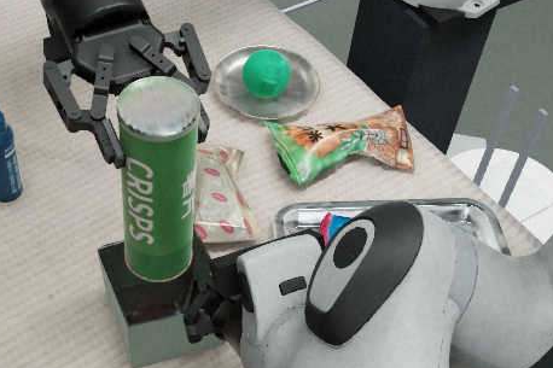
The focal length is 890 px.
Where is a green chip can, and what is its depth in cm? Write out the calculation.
Position in the image: (166, 250)
Opposite edges: (122, 202), (194, 202)
Size in the image = 194 - 122 = 72 px
Actual size: about 6.2 cm
Depth = focal length * actual size / size in the image = 890 * 6.2 / 72 = 76.6 cm
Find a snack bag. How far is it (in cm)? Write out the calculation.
Position in the image: (303, 159)
Opposite edges: (277, 154), (410, 137)
Size in the image = sqrt((410 - 277)^2 + (154 - 137)^2) = 134 px
Actual size: about 16.7 cm
Depth = focal length * actual size / size in the image = 890 * 16.7 / 134 = 110.9 cm
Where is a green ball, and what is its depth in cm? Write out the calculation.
Position in the image: (272, 77)
Opposite edges: (242, 73), (290, 73)
Size in the image = 290 - 242 = 48 px
Actual size: about 6.0 cm
Depth = focal length * actual size / size in the image = 890 * 6.0 / 48 = 111.2 cm
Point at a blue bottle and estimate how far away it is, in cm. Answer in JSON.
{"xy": [5, 164], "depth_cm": 98.7}
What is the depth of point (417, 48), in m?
1.28
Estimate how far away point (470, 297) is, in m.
0.58
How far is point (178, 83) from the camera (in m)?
0.71
